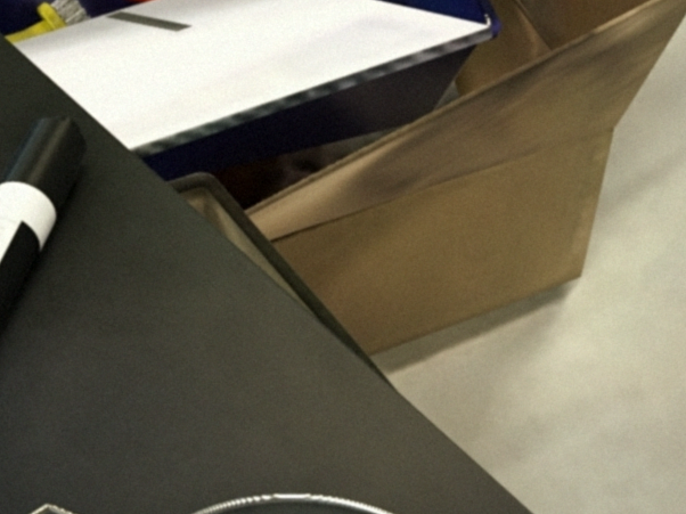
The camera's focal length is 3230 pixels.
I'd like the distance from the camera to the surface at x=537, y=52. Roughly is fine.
Approximately 1.8 meters
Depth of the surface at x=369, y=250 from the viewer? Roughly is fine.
Approximately 1.7 meters
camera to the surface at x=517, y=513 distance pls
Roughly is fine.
Approximately 0.8 meters
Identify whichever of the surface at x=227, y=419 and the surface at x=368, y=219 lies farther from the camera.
The surface at x=368, y=219
